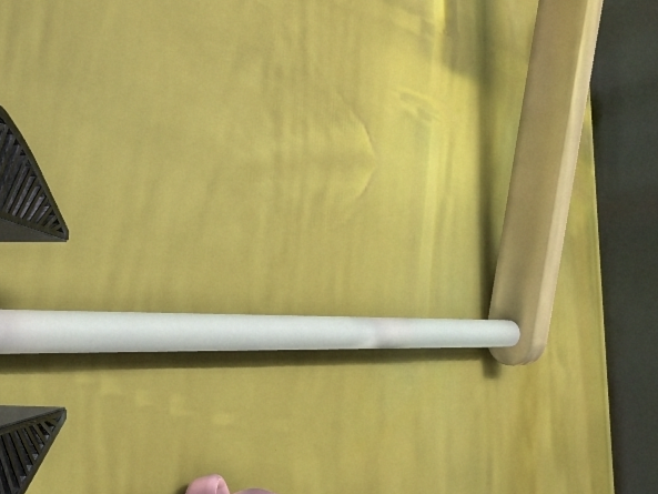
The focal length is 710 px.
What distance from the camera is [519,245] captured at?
13.60 inches

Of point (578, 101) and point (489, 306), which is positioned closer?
point (578, 101)

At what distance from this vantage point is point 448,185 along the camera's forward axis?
0.356 meters

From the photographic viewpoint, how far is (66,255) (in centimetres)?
23.3

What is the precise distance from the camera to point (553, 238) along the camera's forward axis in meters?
0.334

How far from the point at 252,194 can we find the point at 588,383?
24.6 cm

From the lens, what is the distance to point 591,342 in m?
0.422

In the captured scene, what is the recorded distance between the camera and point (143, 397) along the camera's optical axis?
24.5 centimetres

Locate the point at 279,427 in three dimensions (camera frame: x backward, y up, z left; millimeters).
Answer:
(-279, -71, 20)

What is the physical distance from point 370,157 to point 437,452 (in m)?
0.140

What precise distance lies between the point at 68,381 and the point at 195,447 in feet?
0.175

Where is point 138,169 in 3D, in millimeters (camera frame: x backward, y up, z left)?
(-252, 28, 68)

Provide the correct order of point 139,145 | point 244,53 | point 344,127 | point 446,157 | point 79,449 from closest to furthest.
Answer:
point 79,449
point 139,145
point 244,53
point 344,127
point 446,157

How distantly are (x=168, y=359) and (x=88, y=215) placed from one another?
0.057 metres

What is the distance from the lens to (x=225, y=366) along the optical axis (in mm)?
267

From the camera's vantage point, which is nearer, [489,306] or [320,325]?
[320,325]

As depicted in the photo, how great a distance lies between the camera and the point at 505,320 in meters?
0.349

